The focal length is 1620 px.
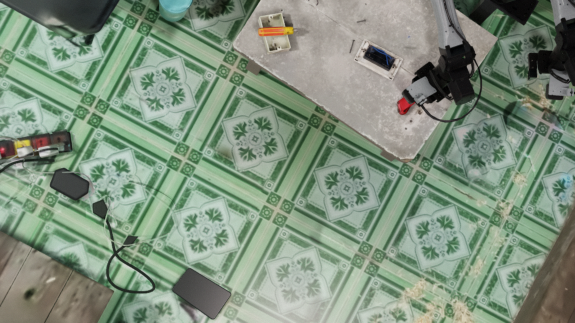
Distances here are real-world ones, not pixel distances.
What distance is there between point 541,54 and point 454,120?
29.1 centimetres

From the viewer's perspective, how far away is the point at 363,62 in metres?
4.431

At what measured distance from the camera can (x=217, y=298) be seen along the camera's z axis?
4.605m

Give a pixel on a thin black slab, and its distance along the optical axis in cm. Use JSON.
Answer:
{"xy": [209, 294], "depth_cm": 460.3}

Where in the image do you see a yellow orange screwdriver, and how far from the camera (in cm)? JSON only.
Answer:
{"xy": [266, 30], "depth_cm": 434.7}

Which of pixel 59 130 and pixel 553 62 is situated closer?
pixel 553 62

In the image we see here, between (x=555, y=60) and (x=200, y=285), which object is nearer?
(x=555, y=60)

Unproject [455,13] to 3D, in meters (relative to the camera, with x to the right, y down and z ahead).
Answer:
(0.431, -0.382, 4.172)

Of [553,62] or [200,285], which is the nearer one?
[553,62]

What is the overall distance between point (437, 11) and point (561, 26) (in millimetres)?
326

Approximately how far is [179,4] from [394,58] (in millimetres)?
608

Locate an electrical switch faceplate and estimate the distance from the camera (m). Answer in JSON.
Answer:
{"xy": [367, 54], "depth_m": 4.412}

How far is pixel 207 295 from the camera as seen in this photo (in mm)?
4603

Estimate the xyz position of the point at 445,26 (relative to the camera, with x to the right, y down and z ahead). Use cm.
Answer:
(40.7, -34.7, 417.2)

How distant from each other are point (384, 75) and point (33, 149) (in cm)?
100.5

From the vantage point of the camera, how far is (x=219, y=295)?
15.112 ft

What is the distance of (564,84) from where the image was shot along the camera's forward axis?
4.179 meters

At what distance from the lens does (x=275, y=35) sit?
14.298 feet

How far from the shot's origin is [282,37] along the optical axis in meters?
4.411

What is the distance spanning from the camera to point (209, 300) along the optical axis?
4.602 m

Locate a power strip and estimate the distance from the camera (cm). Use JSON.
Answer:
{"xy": [42, 142], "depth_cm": 455.7}
